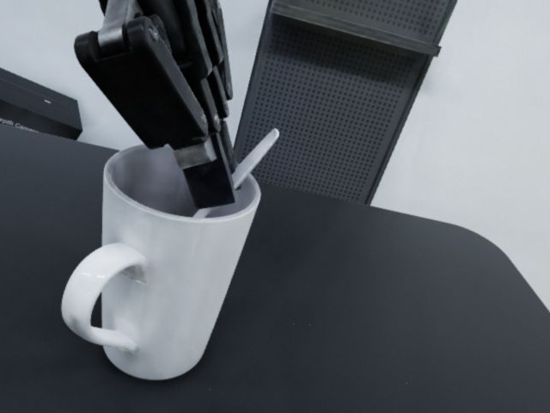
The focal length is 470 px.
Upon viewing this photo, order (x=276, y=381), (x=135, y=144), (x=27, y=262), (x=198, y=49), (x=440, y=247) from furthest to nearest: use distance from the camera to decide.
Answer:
(x=135, y=144) → (x=440, y=247) → (x=27, y=262) → (x=276, y=381) → (x=198, y=49)

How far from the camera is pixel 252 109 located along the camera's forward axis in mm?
934

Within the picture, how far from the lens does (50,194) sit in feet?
1.415

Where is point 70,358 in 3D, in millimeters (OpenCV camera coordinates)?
(-127, 94, 291)

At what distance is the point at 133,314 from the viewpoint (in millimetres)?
261

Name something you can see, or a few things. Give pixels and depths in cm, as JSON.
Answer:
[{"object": "white utensil", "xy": [258, 151], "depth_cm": 24.0}]

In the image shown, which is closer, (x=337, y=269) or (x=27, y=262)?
(x=27, y=262)

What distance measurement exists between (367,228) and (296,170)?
47.7 cm

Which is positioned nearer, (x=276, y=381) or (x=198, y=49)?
(x=198, y=49)

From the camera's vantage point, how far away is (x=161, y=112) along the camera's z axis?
186 mm

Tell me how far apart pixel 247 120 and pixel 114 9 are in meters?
0.784

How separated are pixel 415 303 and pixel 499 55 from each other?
2.097 feet

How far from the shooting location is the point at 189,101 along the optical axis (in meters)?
0.187

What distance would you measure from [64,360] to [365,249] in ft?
1.018

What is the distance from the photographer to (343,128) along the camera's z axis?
3.125 feet

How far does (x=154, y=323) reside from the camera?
262mm

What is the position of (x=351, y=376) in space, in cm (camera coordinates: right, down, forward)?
(5.5, 12.2, 34.2)

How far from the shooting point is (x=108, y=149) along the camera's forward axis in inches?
21.01
